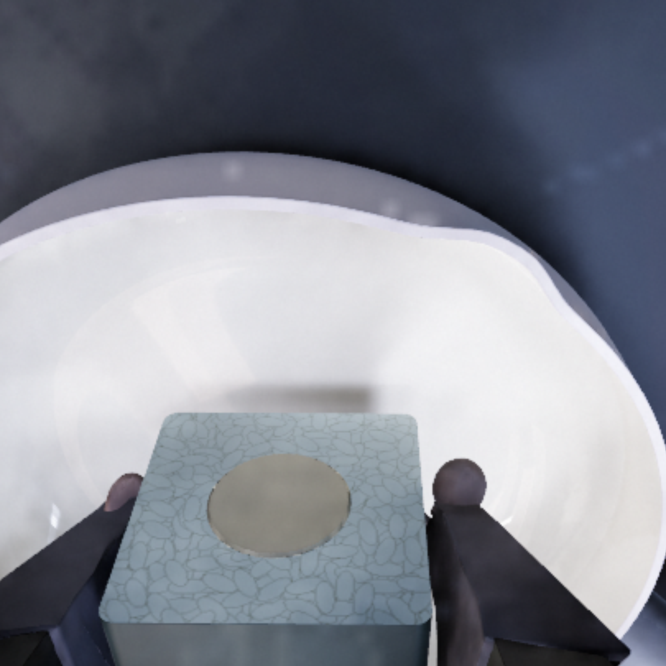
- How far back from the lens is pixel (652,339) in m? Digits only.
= 0.123
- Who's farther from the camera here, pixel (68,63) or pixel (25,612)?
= pixel (68,63)
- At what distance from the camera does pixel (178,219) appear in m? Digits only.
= 0.107
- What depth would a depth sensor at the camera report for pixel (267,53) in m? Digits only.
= 0.102
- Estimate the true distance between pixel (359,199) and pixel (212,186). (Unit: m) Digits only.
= 0.015
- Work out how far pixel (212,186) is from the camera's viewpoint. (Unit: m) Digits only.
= 0.082
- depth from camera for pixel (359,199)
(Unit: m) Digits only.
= 0.082
